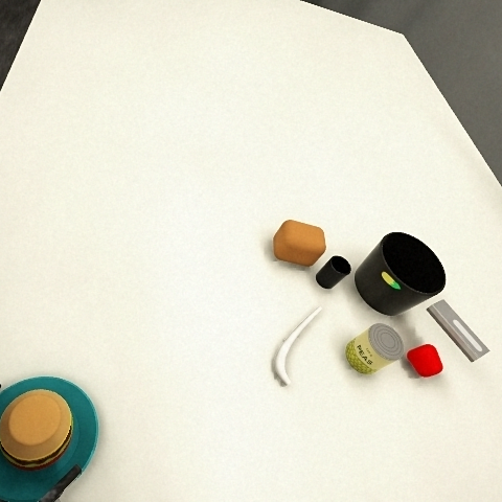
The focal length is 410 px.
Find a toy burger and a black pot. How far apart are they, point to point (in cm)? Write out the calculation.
Toy burger: pixel (46, 426), depth ≈ 29.1 cm
Black pot: pixel (403, 258), depth ≈ 56.4 cm
Gap across the image ≈ 40.2 cm
Depth gap = 56.4 − 29.1 = 27.3 cm
Straight-line distance = √(gap across the image² + depth gap²) = √(40.2² + 27.3²) = 48.6 cm
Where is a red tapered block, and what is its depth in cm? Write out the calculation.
Location: (431, 363)
Edges: (419, 346), (431, 376)
Apparent size = √((431 − 419)² + (376 − 346)²) = 32 px
Physical size ≈ 3.6 cm
Distance from the camera = focal length × physical size ÷ apparent size = 410 × 3.6 ÷ 32 = 46.1 cm
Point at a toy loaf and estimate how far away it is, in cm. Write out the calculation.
Location: (300, 251)
Edges: (274, 236), (326, 249)
Apparent size = √((326 − 274)² + (249 − 236)²) = 54 px
Physical size ≈ 6.9 cm
Distance from the camera = focal length × physical size ÷ apparent size = 410 × 6.9 ÷ 54 = 52.4 cm
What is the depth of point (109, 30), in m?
0.742
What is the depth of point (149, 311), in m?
0.440
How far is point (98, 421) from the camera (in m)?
0.362
